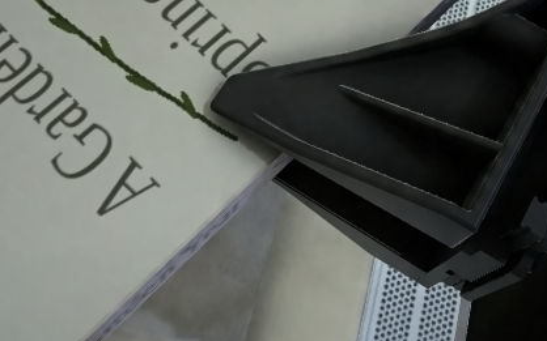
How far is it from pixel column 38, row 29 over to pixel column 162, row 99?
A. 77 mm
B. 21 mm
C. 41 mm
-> C
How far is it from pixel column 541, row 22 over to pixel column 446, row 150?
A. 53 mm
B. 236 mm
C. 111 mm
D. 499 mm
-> A
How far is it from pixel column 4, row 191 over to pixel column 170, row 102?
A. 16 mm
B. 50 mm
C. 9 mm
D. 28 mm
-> B
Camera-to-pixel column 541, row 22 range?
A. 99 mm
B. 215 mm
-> B
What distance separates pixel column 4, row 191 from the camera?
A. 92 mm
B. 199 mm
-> B
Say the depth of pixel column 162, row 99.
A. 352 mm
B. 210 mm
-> B
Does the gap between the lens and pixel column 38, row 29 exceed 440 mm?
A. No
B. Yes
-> A
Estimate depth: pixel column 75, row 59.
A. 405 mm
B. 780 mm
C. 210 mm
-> C
